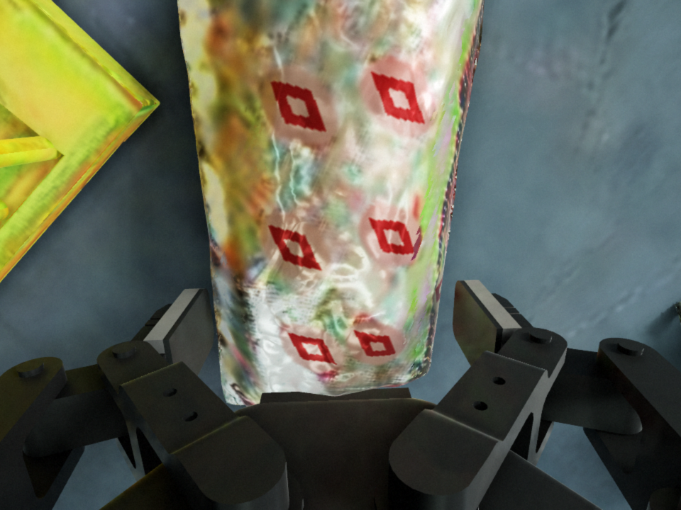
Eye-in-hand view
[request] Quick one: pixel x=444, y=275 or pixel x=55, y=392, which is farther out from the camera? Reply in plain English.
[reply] Pixel x=444, y=275 is more distant.
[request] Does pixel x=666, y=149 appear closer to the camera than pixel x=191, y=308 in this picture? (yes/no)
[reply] no
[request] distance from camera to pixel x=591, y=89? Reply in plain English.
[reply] Looks like 156 mm.
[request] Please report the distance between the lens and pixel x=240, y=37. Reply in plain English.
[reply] Pixel x=240, y=37 sits about 113 mm away.
